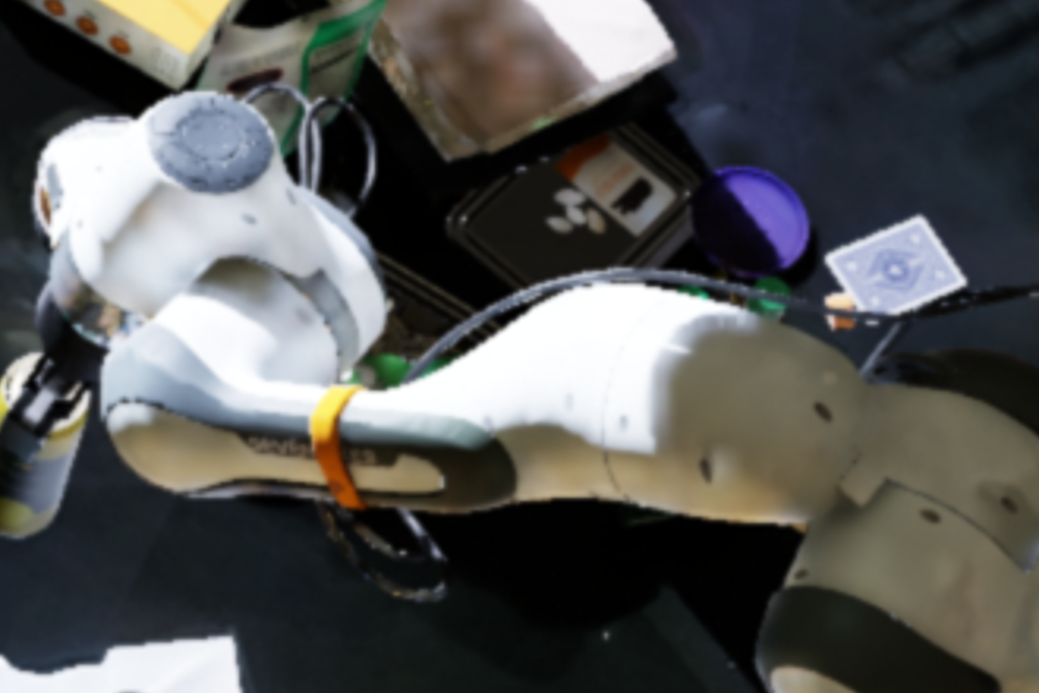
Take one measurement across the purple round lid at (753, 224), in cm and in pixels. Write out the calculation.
Real span ≈ 8.8 cm
Edges: (689, 203), (805, 242)
Span in the image = sqrt((805 - 689)^2 + (242 - 203)^2) = 122 px
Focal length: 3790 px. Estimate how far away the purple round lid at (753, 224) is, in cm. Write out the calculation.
Depth = focal length * real span / span in the image = 3790 * 8.8 / 122 = 273.4 cm
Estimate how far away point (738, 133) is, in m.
2.78
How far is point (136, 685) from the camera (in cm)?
248.8
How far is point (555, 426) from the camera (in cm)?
191.6
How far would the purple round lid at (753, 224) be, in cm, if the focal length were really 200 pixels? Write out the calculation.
Depth = focal length * real span / span in the image = 200 * 8.8 / 122 = 14.4 cm
